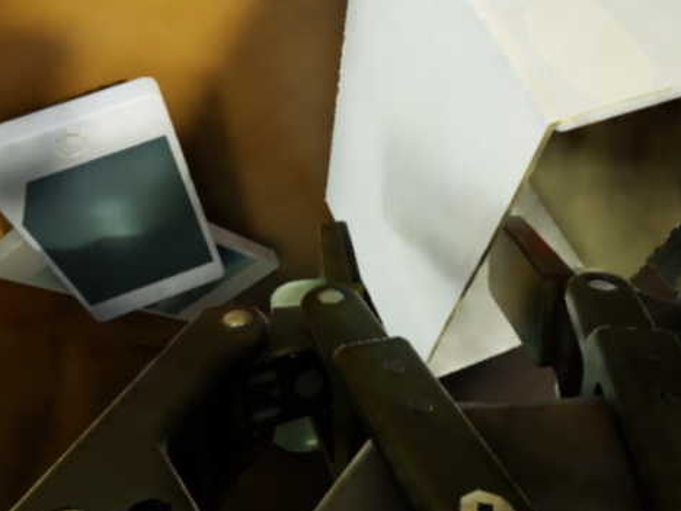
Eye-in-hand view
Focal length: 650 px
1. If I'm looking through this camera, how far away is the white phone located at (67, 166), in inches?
Close to 6.7 inches.
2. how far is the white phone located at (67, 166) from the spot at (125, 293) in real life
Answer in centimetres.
Somewhere around 7.8 centimetres.
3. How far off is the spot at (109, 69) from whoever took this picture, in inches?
The camera is 6.6 inches from the spot at (109, 69).
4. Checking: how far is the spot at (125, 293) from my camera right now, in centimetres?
About 23.7 centimetres from the camera.
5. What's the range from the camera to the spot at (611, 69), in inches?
4.6 inches from the camera.
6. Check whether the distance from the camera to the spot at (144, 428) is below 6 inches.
yes
